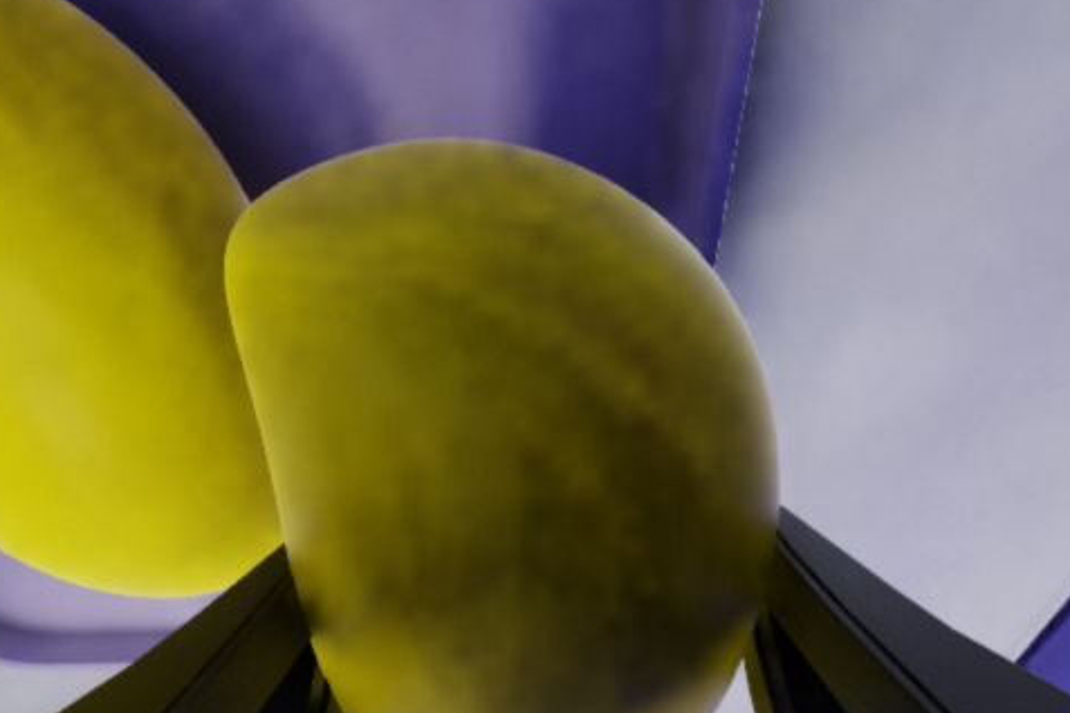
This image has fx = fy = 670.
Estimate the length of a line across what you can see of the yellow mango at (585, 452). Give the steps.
Physical size ≈ 5.0 cm
Opposite edges: (283, 525), (773, 408)
Size in the image = √((773 - 283)² + (525 - 408)²) = 504 px
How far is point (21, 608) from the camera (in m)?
0.205
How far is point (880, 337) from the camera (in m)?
0.151
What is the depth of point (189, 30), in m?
0.108
